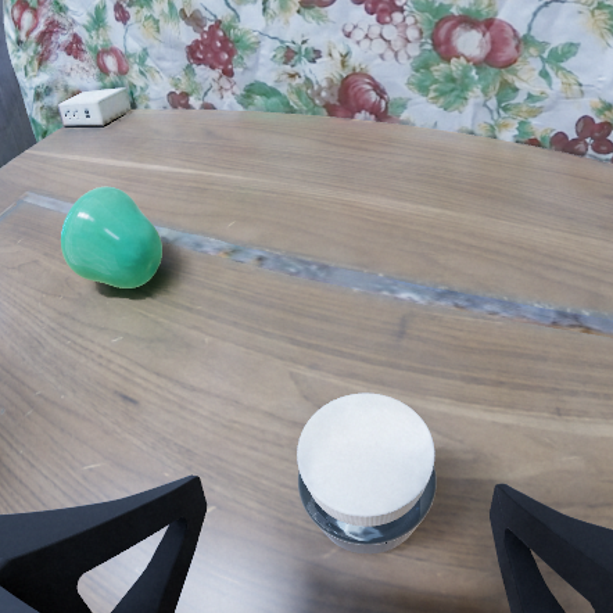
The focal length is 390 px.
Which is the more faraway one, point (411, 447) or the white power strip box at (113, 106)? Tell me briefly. I'd go with the white power strip box at (113, 106).
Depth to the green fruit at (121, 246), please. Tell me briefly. 23.3 cm.
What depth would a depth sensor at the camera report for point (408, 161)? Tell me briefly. It's roughly 35.5 cm from the lens.
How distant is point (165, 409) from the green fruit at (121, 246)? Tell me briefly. Somewhere around 10.7 cm.
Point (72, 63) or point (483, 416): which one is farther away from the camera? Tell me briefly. Point (72, 63) is further away.
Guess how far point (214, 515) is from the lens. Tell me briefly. Roughly 16.4 cm from the viewpoint.
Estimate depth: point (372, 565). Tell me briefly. It's about 14.1 cm away.
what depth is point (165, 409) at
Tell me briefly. It's roughly 20.5 cm from the lens.
